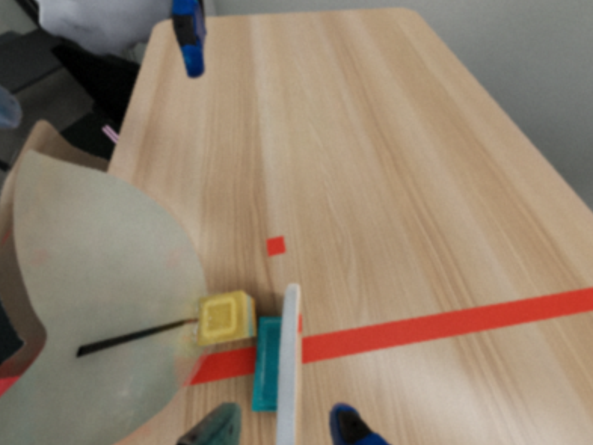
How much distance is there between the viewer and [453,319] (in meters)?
0.221

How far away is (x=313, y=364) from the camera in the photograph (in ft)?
0.682

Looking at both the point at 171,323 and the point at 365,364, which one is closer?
the point at 171,323

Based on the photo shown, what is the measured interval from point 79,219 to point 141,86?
16.46 inches

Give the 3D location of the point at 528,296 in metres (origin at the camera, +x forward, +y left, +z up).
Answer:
(0.229, -0.239, -0.073)

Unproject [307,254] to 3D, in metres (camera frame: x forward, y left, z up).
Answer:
(0.249, -0.013, -0.032)

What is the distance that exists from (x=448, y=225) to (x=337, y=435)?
25.3 cm

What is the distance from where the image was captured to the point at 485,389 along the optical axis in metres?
0.199

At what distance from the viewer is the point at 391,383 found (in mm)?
201

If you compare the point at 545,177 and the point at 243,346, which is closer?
the point at 243,346

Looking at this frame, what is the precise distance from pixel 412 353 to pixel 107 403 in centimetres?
21.9

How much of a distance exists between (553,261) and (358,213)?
0.712 ft

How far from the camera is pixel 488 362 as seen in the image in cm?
20.7

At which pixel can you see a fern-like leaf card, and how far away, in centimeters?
(272, 358), 19.0 centimeters

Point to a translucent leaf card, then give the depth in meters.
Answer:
(119, 294), 0.096 meters

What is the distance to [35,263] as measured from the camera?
63 mm

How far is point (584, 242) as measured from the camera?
252 millimetres

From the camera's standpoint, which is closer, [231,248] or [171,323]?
[171,323]

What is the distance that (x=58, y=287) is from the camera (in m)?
0.071
